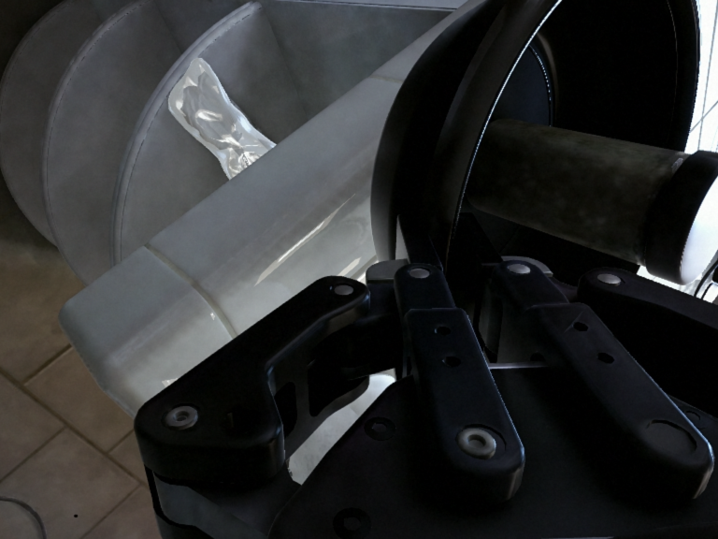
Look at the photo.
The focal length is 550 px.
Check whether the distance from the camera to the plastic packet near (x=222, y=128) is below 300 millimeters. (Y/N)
N

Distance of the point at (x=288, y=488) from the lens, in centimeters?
Roughly 8.5 centimeters

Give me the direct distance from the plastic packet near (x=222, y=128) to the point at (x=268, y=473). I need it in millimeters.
Roughly 496 millimeters

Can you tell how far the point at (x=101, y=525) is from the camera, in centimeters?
Roughly 139.6 centimeters

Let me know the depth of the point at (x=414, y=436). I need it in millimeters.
Roughly 87 millimeters

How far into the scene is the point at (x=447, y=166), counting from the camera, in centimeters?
Roughly 14.9 centimeters

